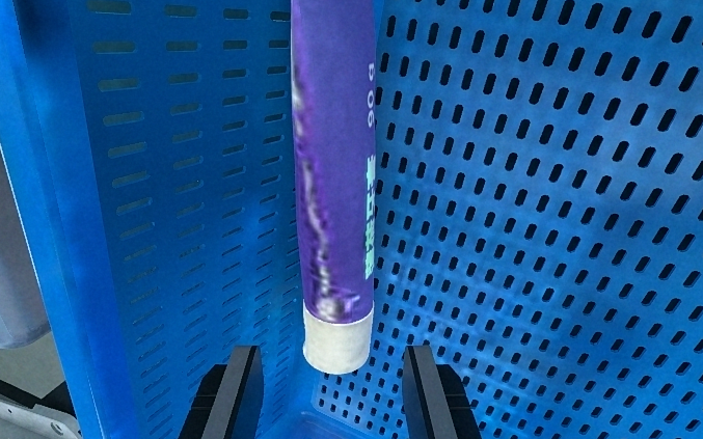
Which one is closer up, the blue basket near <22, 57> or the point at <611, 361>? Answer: the blue basket near <22, 57>
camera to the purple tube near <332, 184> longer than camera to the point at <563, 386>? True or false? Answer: false
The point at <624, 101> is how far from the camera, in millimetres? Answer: 127 millimetres
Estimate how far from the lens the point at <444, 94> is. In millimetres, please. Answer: 145 millimetres
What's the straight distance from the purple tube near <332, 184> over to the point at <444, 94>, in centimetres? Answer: 5 centimetres
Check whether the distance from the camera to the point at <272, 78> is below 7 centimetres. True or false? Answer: false
